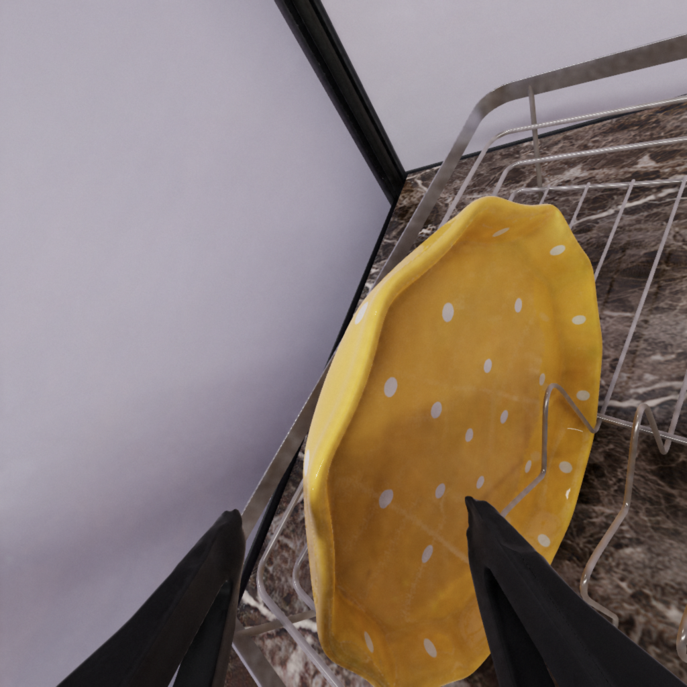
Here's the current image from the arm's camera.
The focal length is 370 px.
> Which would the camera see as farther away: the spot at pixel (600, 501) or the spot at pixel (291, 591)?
The spot at pixel (291, 591).
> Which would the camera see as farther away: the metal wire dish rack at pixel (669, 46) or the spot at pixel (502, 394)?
The metal wire dish rack at pixel (669, 46).
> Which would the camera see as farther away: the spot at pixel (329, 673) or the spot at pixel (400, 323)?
The spot at pixel (329, 673).
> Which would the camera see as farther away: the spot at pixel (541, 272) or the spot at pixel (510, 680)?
The spot at pixel (541, 272).
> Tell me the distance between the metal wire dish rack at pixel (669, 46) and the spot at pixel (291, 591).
44.6 cm.
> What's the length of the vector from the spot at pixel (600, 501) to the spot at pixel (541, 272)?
14.5 cm.
